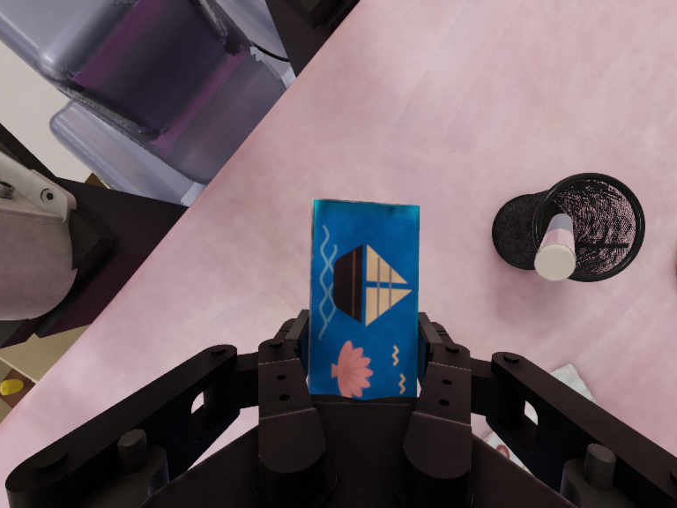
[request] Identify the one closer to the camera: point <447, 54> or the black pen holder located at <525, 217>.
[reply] The black pen holder located at <525, 217>
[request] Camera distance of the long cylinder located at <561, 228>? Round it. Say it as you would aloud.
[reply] Nine inches
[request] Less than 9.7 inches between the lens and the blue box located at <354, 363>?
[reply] Yes
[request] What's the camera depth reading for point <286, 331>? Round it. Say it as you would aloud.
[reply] Five inches
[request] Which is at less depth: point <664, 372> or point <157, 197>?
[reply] Point <664, 372>
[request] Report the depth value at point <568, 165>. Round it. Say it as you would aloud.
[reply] Thirteen inches
